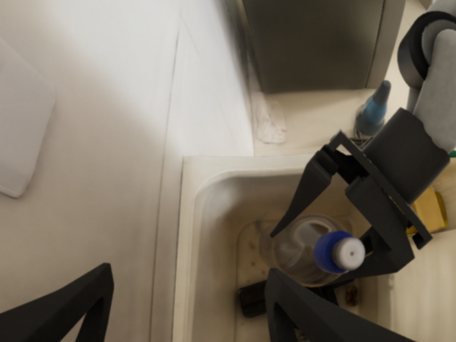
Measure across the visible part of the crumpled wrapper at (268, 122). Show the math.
Real size ≈ 13.9 cm
Edge pixels: (257, 123), (285, 121)
Size in the image = √((285 − 257)² + (123 − 121)²) = 28 px
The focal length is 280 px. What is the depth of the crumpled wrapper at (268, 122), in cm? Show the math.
Distance = focal length × real size ÷ size in the image = 280 × 13.9 ÷ 28 = 139.0 cm
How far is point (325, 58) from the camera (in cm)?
109.9
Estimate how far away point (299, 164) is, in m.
0.335
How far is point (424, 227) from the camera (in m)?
0.136
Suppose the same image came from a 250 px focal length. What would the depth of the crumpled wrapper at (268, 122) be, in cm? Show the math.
Distance = focal length × real size ÷ size in the image = 250 × 13.9 ÷ 28 = 124.1 cm
